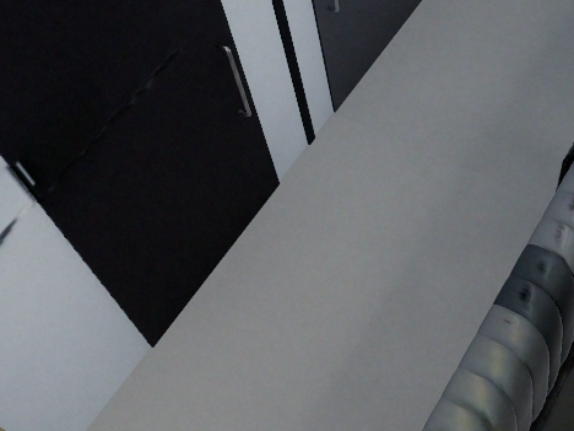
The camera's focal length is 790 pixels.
Okay, how far behind the spot at pixel (391, 370) does the spot at pixel (540, 87) sit in m? Answer in JSON.
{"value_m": 0.61}

depth check: the spot at pixel (444, 384) vs the spot at pixel (432, 193), which is farther
Answer in JSON.
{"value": "spot at pixel (432, 193)"}

Compute the norm of the vector from the spot at pixel (540, 87) to the spot at pixel (444, 384). I need it in m. Answer in JSON.
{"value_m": 1.51}

In the actual world, the spot at pixel (488, 314) is how far from the spot at pixel (421, 313) in m? Answer in JSON.
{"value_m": 1.11}

Give me the direct distance from the spot at pixel (432, 193) to the spot at pixel (391, 370). I need it in m. Answer in JSON.
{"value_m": 0.82}

Which is at less depth: the spot at pixel (421, 313) or the spot at pixel (488, 314)? Answer in JSON.
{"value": "spot at pixel (488, 314)"}

From where this photo was taken, how far away is the spot at pixel (336, 330) in m? Answer in JSON.
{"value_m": 3.08}

